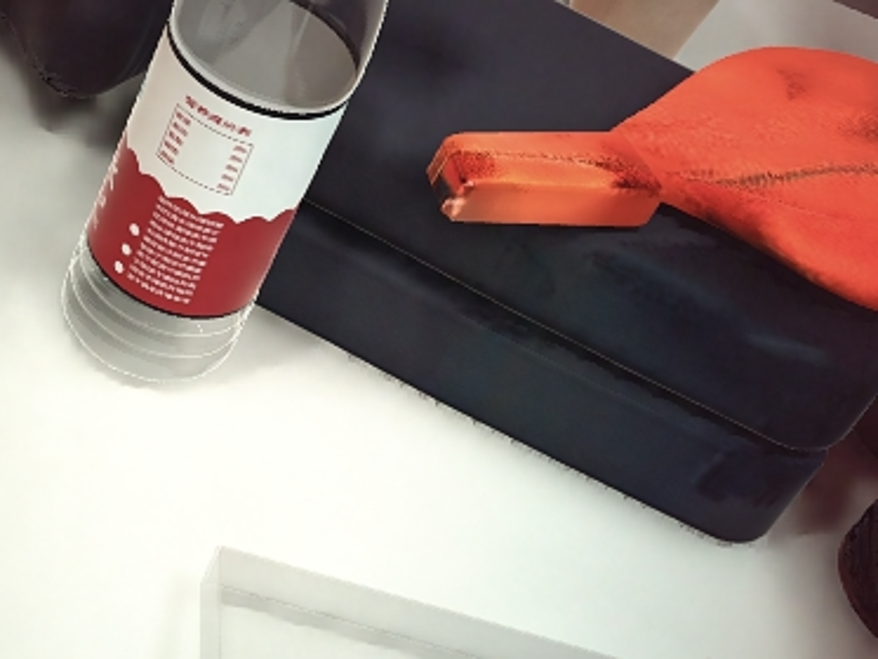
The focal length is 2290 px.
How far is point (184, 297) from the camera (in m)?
0.752
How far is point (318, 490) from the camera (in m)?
0.778
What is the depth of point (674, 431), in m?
0.807
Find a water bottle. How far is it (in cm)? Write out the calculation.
Pixel: (229, 140)
Edge pixels: (122, 132), (298, 204)
Span in pixels = sqrt((298 - 122)**2 + (204 - 132)**2) = 190 px
True span ~ 6.1 cm
Depth = focal length * true span / span in pixels = 2290 * 6.1 / 190 = 73.5 cm
